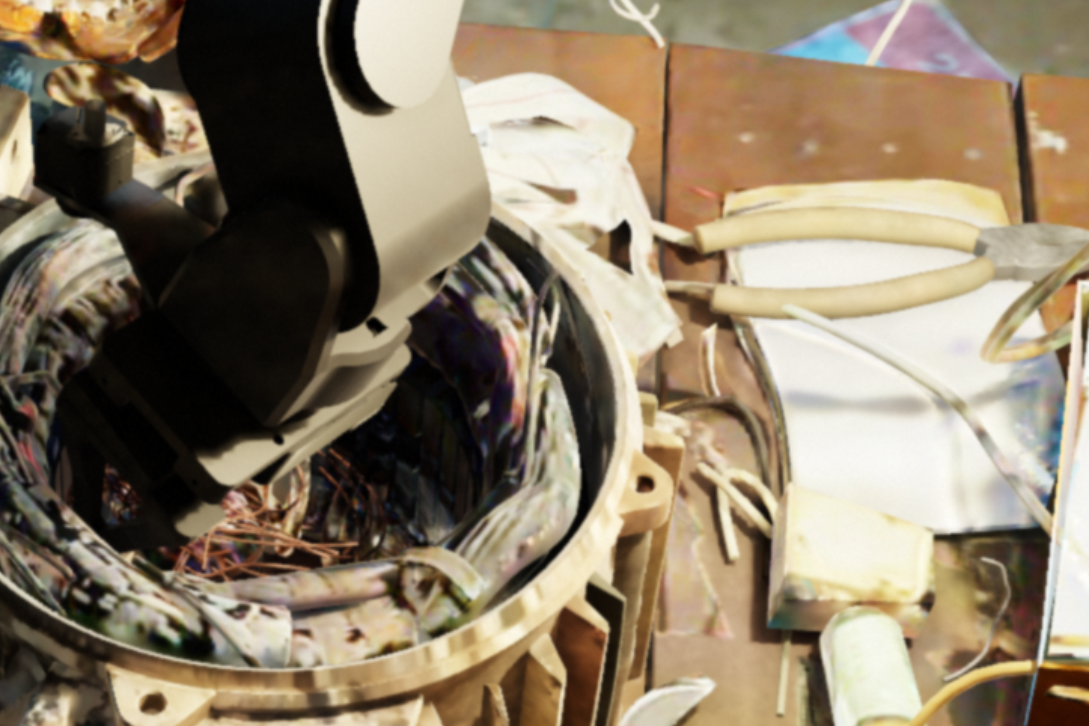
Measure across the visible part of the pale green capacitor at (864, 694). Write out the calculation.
True size ≈ 3.1 cm
Endpoints: (831, 703), (915, 682)
Apparent size = √((915 - 831)² + (703 - 682)²) = 87 px
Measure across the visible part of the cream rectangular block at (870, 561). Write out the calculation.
True size ≈ 6.1 cm
Endpoints: (771, 554), (933, 566)
Apparent size = √((933 - 771)² + (566 - 554)²) = 162 px
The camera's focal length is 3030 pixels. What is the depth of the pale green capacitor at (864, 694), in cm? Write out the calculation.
Depth = focal length · true size / apparent size = 3030 · 3.1 / 87 = 108.0 cm
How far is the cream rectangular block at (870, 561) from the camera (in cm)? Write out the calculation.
Depth = focal length · true size / apparent size = 3030 · 6.1 / 162 = 114.1 cm
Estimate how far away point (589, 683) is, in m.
1.003
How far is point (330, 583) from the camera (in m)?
0.974
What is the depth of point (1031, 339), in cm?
125.7
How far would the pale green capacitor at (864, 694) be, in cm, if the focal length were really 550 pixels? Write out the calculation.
Depth = focal length · true size / apparent size = 550 · 3.1 / 87 = 19.6 cm
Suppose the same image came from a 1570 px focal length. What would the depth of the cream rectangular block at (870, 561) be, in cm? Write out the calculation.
Depth = focal length · true size / apparent size = 1570 · 6.1 / 162 = 59.1 cm
